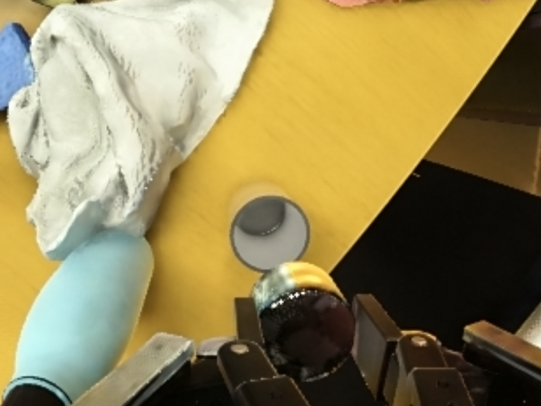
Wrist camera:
The camera sees the white cloth @ (x=140, y=105) at a depth of 13.4 inches.
The depth of the metallic cup @ (x=279, y=231) is 16.3 inches.
Comparing how far the point at (x=49, y=154) and the point at (x=231, y=296) are from the camera, the nearer is the point at (x=49, y=154).
